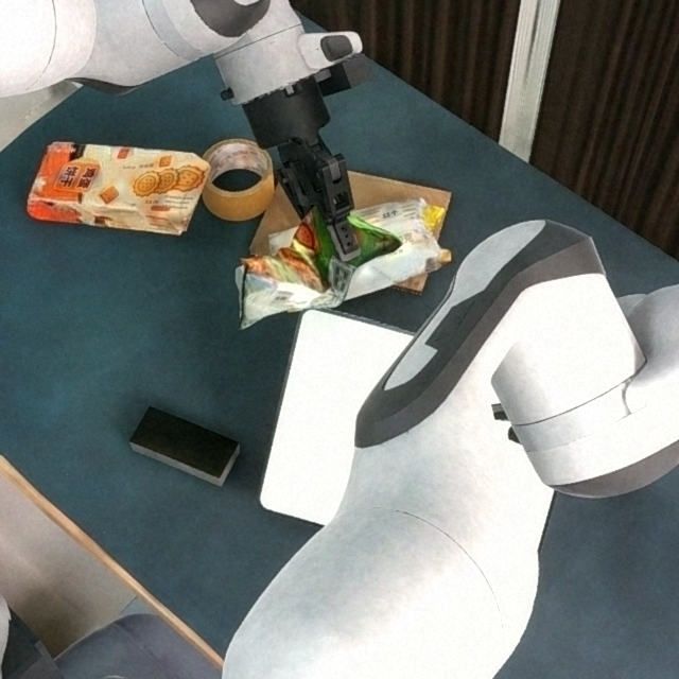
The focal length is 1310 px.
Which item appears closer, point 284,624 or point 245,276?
point 284,624

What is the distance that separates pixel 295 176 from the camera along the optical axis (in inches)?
49.03

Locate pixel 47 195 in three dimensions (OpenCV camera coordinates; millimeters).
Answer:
(-352, -173, 1581)

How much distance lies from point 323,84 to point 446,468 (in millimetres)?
703

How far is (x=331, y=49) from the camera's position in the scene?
1228mm

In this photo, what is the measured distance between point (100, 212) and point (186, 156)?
12.2cm

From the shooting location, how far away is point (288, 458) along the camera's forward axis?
1.368 metres

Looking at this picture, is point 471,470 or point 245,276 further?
point 245,276

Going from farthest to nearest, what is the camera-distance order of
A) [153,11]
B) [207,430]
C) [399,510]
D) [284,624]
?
1. [207,430]
2. [153,11]
3. [399,510]
4. [284,624]

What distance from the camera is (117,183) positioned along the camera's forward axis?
1.566m

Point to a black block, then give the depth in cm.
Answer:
[205,453], 142.1 cm

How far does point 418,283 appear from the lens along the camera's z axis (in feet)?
5.091

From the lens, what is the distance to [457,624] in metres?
0.589

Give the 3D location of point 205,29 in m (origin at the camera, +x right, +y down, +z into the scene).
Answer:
(-0.114, -0.263, 1.111)

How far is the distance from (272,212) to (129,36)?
49.8cm

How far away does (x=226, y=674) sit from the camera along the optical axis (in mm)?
580

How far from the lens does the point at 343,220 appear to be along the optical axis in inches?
49.06

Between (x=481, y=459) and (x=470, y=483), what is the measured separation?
0.020 metres
